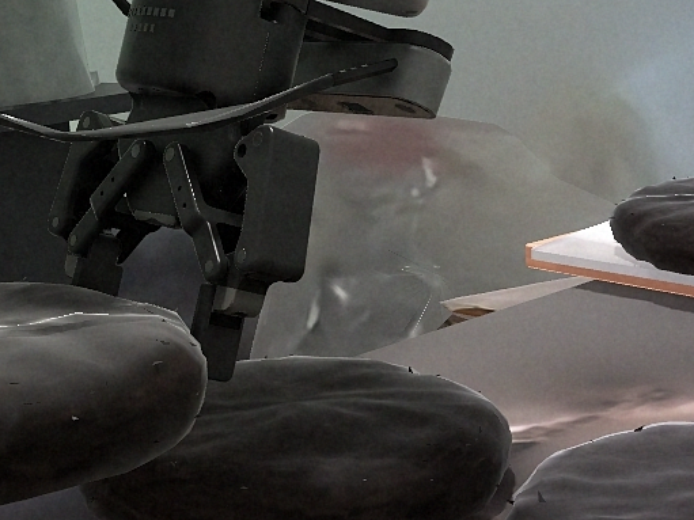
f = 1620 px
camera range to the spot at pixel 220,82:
26.0 in
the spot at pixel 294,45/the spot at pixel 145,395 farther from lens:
the spot at pixel 294,45
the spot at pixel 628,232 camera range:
44.6 in
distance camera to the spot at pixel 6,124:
23.5 in
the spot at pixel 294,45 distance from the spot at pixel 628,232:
19.8 in
